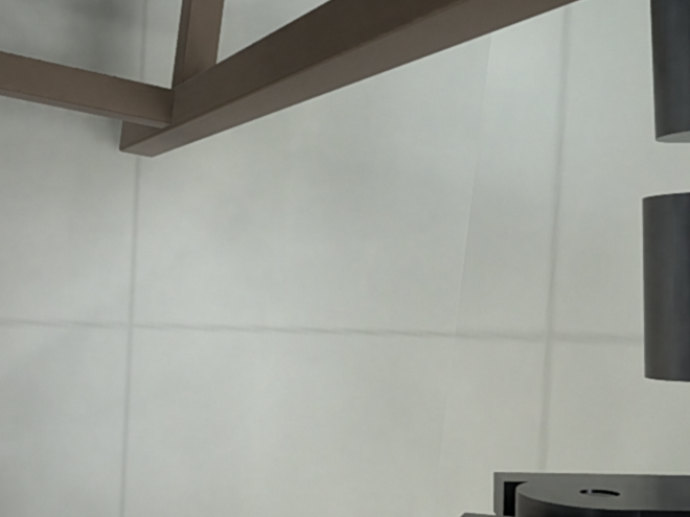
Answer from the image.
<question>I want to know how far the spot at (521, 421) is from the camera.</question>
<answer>134.2 cm</answer>
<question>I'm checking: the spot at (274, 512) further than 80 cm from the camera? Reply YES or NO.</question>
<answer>YES</answer>
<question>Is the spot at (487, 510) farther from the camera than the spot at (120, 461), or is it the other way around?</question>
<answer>the spot at (487, 510)</answer>
